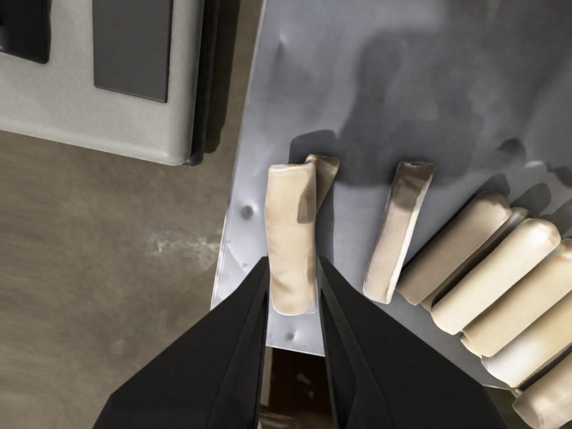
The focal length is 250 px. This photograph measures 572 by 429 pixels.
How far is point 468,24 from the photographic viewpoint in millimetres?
141

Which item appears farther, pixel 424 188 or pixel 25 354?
pixel 25 354

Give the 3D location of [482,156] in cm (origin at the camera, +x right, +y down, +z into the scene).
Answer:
(13.1, -3.9, 16.2)

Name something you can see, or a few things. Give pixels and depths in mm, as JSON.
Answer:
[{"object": "beige cylindrical roll", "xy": [293, 277], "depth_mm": 155}]

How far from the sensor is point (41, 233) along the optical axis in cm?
87.0

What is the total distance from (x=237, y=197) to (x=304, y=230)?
0.185 feet

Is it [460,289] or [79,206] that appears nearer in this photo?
[460,289]

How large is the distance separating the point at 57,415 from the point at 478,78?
177.4 centimetres

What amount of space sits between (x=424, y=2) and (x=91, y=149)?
935mm

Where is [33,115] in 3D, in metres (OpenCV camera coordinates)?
(-0.547, -0.214, 0.566)

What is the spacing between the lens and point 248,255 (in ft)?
0.61

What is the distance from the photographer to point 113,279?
917mm

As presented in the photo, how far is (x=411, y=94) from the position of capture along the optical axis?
0.15m

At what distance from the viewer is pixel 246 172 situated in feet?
0.55

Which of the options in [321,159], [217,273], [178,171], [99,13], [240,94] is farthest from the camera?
[178,171]

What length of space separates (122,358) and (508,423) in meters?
1.23

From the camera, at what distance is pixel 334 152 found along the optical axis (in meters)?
0.16

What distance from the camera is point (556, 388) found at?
0.15m
